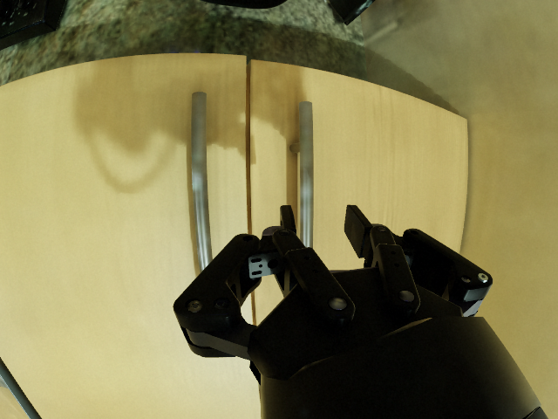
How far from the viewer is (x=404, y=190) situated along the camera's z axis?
295 mm

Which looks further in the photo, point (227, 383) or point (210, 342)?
point (227, 383)

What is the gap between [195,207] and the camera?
0.178 m

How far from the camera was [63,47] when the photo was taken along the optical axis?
30.9 cm

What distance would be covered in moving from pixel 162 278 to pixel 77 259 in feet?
0.292

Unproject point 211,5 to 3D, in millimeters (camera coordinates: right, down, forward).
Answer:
(-158, -477, 417)

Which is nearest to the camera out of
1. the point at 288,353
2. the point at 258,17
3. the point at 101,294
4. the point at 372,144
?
the point at 288,353

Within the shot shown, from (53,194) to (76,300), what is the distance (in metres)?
0.107

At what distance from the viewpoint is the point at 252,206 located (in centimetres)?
22.5

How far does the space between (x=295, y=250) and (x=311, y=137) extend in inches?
5.02

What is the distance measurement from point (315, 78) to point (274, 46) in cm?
36.4

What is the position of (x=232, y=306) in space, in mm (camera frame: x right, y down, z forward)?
(-16, 33, 77)

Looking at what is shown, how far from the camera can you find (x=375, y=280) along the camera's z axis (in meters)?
0.092

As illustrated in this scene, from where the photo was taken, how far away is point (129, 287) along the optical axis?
194 millimetres

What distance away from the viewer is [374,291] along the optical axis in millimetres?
85

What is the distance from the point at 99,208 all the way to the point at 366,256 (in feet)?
0.705

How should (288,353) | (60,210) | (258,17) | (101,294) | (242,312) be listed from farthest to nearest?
(258,17)
(242,312)
(101,294)
(60,210)
(288,353)

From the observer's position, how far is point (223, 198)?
215 millimetres

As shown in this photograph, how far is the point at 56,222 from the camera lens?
159mm

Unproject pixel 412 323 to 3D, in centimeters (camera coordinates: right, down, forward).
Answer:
(2.9, 2.4, 4.3)

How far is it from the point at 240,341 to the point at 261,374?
0.015m

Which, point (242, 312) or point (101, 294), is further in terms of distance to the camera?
point (242, 312)

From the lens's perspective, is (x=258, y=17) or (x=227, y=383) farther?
(x=258, y=17)

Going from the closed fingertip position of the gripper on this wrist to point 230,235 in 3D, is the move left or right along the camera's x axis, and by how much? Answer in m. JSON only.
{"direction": "left", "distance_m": 0.073}

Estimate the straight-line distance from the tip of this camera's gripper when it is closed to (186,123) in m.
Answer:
0.136

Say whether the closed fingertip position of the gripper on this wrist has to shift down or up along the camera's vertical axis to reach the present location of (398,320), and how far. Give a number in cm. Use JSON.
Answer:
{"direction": "down", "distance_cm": 3.3}

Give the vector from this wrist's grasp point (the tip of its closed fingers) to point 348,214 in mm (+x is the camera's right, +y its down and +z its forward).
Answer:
(20, -2, -8)
